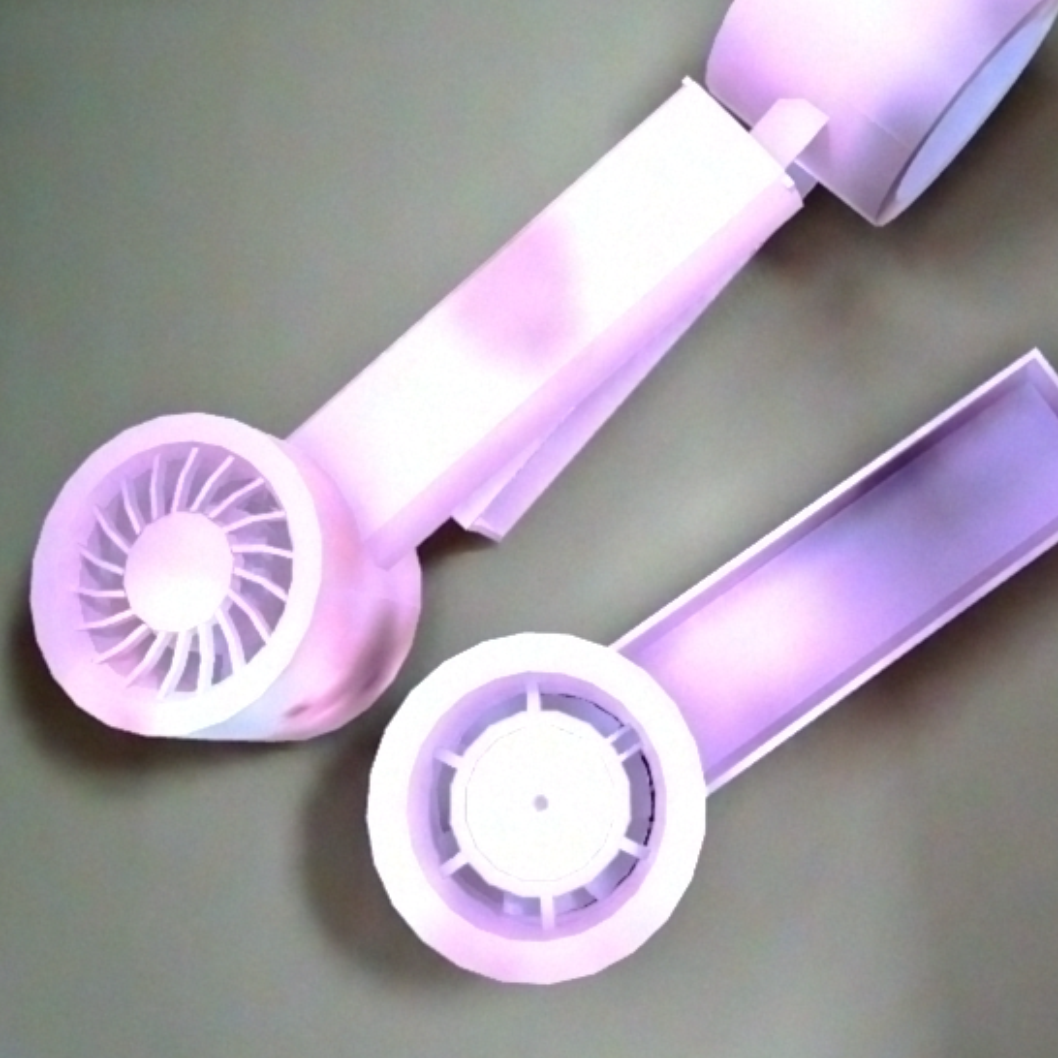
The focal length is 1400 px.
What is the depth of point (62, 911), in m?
0.297
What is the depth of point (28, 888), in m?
0.299
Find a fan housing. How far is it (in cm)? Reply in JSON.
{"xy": [305, 601], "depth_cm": 25.1}
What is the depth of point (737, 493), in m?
0.312
